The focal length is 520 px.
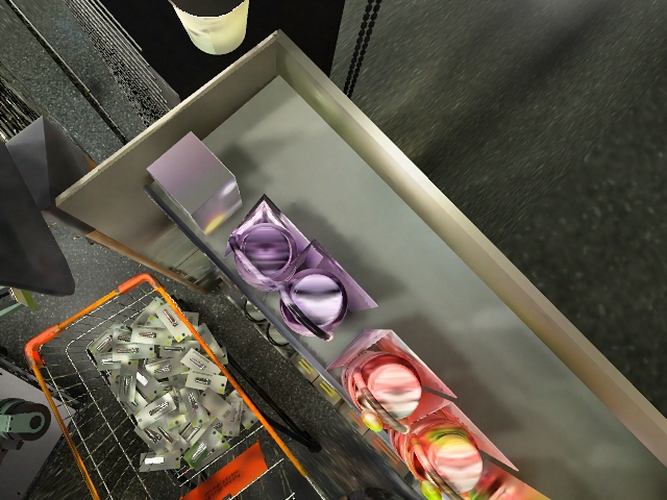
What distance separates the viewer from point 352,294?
63.3cm

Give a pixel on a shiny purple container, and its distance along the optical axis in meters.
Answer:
[258,261], 0.593 meters

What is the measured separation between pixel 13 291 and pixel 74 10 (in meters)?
0.573

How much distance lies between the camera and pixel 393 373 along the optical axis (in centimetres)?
56.0

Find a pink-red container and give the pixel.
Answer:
(395, 370)

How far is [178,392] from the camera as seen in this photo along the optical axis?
1592mm

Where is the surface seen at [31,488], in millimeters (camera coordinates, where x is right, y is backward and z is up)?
(-986, -1705, -779)

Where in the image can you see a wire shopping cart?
(221, 480)

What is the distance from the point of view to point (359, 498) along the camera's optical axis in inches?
77.62

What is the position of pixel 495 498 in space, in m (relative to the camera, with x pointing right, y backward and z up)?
(0.202, -0.649, -0.310)

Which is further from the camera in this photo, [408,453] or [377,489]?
[377,489]

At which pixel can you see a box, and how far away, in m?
[179, 172], 0.616 m

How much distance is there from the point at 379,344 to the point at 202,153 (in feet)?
1.125

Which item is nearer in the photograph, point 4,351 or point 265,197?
point 265,197

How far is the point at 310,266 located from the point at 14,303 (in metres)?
0.495

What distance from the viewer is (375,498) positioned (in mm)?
1953

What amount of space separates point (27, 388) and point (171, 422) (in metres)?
0.494

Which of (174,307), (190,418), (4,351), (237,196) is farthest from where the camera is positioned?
(4,351)

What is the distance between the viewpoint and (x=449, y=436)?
57.0cm

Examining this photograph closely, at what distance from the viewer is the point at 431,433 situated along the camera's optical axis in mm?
588

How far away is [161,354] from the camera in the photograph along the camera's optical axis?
5.268 feet
